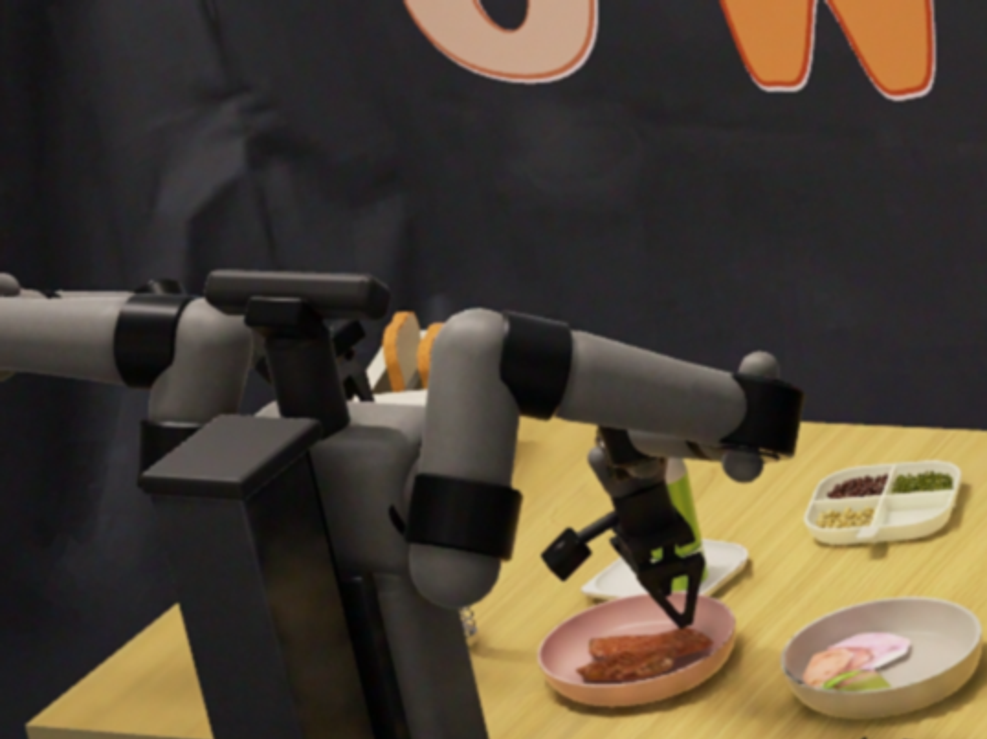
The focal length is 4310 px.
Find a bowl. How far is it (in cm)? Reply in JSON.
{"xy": [934, 624], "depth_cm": 422.8}
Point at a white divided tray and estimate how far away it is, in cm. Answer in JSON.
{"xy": [921, 514], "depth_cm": 449.0}
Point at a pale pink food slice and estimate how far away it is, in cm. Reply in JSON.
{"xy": [892, 646], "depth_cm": 420.7}
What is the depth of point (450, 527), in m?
3.70
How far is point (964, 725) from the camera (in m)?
4.05
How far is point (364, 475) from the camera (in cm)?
375.3
